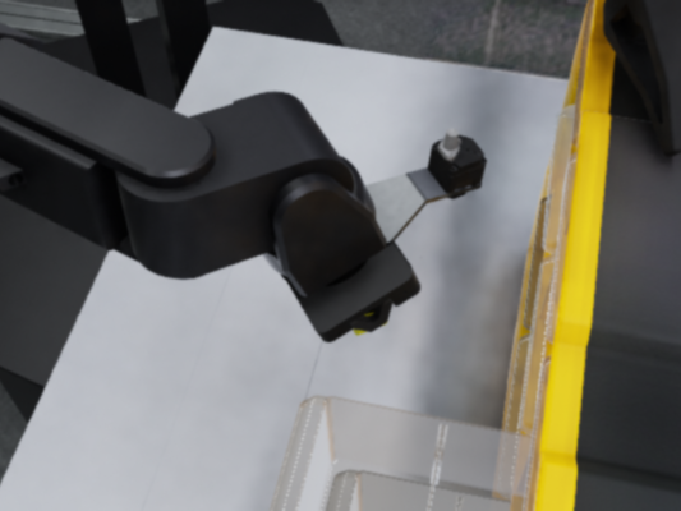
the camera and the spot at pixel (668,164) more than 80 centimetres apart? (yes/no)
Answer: no
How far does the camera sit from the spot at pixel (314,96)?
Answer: approx. 92.4 centimetres
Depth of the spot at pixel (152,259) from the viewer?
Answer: approx. 49.5 centimetres
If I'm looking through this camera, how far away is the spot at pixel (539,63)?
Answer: approx. 183.0 centimetres
